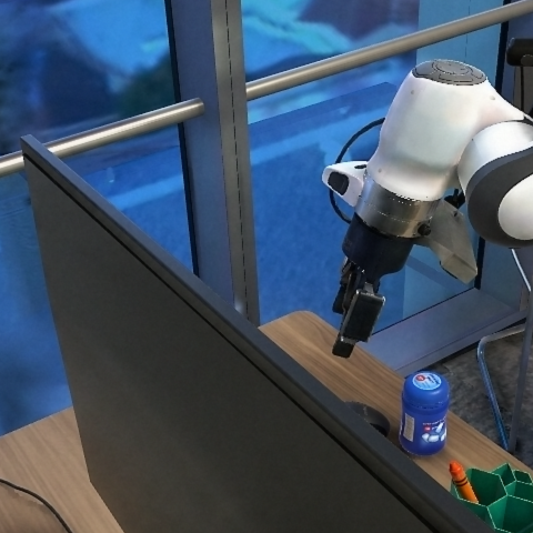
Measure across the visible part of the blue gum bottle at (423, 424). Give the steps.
Real span: about 5.5 cm
Opposite edges: (400, 422), (446, 426)
Span in pixels = sqrt((446 - 400)^2 + (426 - 422)^2) = 46 px
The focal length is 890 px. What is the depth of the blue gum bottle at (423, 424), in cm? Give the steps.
Distance from the camera = focal length * real span / span in pixels = 890 * 5.5 / 46 = 106.4 cm
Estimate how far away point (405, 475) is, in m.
0.390
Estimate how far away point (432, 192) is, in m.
0.930
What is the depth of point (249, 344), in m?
0.485
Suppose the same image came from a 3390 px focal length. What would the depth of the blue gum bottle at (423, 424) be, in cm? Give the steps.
Distance from the camera = focal length * real span / span in pixels = 3390 * 5.5 / 46 = 405.3 cm
